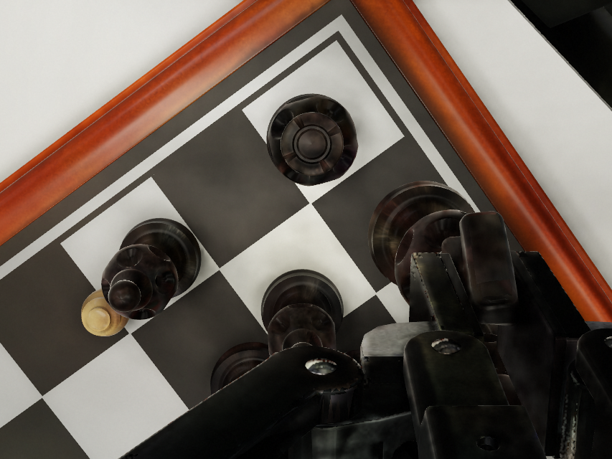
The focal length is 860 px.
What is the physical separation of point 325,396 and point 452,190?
4.96 inches

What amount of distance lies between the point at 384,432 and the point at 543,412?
0.036 m

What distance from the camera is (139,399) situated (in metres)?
0.302

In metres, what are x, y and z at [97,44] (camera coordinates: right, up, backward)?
(-0.075, 0.066, -0.305)

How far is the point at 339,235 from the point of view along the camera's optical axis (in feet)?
0.971

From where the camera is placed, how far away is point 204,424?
0.338ft

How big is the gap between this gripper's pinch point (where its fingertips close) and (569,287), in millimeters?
142

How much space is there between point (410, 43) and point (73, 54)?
12.0cm

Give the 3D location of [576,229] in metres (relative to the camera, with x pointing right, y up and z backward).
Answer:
(0.099, 0.000, -0.315)

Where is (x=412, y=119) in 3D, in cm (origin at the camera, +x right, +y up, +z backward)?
(3.6, 3.7, -29.1)

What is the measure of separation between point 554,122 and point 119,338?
0.570 feet

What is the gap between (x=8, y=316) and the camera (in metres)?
0.298

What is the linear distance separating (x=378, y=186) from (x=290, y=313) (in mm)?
65

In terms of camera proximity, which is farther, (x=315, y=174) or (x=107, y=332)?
(x=107, y=332)

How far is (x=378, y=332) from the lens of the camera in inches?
5.48

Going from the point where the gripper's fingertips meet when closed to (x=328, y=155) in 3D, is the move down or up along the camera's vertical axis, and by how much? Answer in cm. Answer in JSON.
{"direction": "up", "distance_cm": 3.3}

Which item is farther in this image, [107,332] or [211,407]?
[107,332]

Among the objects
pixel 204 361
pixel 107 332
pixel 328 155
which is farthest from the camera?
pixel 204 361

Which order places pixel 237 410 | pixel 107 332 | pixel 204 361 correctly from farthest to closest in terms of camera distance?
pixel 204 361 → pixel 107 332 → pixel 237 410

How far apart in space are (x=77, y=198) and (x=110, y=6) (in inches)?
2.75

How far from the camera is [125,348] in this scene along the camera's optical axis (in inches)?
11.80

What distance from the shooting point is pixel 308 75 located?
0.949ft

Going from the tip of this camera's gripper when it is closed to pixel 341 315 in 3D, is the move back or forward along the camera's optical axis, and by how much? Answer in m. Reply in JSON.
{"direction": "forward", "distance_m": 0.120}

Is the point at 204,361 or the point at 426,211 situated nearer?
the point at 426,211

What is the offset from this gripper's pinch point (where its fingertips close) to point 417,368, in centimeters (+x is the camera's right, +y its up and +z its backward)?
(-1.7, -0.5, 5.2)

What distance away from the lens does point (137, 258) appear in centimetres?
24.8

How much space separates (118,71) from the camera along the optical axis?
306 millimetres
